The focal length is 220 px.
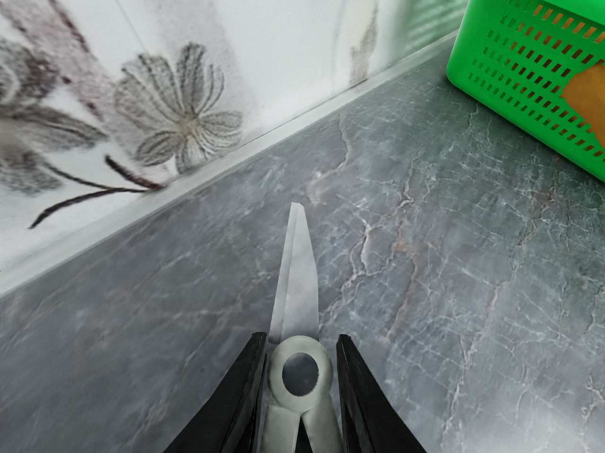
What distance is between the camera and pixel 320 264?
163 mm

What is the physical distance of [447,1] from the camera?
28.7 cm

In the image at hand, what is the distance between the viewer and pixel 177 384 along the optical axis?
132 millimetres

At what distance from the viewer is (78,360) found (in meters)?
0.137

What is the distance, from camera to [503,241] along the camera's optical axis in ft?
0.562

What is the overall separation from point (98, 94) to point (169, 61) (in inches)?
2.07

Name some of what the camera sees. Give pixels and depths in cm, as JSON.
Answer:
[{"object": "green basket", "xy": [492, 37], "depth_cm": 19.2}, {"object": "white scissors", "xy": [307, 365], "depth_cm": 8.6}]

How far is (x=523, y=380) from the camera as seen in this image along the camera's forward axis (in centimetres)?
13.3

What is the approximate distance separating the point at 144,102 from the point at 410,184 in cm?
22.7

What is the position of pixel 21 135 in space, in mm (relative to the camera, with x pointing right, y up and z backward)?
(-178, 58, -137)

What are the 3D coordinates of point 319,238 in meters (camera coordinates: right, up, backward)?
(0.013, -0.010, -0.172)

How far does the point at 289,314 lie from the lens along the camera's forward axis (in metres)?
0.099

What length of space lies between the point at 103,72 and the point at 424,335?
10.70 inches

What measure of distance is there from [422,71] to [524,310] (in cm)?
27.5

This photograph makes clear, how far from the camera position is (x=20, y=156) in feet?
0.469

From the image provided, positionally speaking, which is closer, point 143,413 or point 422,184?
point 143,413

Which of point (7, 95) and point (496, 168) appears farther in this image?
point (496, 168)

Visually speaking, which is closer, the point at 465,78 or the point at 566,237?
the point at 566,237
